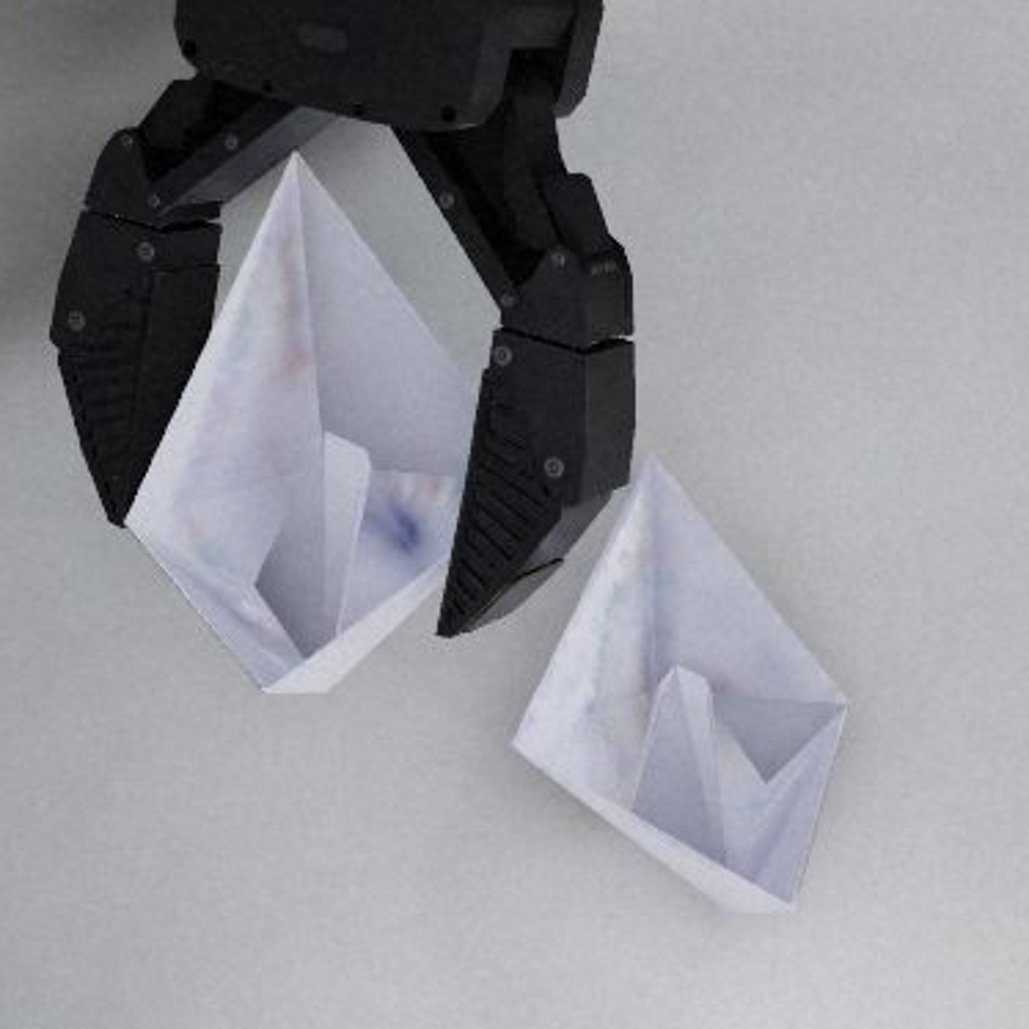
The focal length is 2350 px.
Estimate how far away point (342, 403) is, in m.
0.619
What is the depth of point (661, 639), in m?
0.671
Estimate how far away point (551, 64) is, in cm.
54.7
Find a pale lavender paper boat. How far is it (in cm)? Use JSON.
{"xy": [650, 645], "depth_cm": 67.0}
